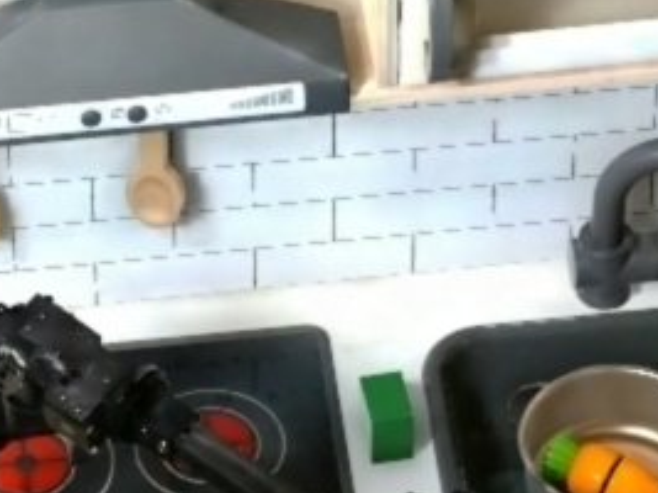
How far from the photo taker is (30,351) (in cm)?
395.7

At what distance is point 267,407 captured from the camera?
4268mm

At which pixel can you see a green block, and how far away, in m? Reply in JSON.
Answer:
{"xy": [385, 420], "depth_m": 4.215}

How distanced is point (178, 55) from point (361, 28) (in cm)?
12.3

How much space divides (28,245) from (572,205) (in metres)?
0.335

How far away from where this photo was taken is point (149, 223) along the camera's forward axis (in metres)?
4.254

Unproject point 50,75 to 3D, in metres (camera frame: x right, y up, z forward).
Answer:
(-0.160, 0.098, 4.054)

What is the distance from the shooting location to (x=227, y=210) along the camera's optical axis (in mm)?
4287

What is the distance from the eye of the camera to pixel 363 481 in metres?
4.232

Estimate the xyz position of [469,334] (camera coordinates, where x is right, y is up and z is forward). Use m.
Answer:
(0.086, -0.053, 4.307)

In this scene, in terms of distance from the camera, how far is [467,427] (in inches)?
170.45

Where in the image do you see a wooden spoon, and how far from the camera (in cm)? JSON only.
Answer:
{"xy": [158, 188], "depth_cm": 423.4}

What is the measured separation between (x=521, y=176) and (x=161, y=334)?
0.240 meters

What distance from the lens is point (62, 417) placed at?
393.8 centimetres

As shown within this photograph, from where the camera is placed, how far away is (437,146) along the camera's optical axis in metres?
4.269

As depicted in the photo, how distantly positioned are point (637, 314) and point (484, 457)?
0.421ft
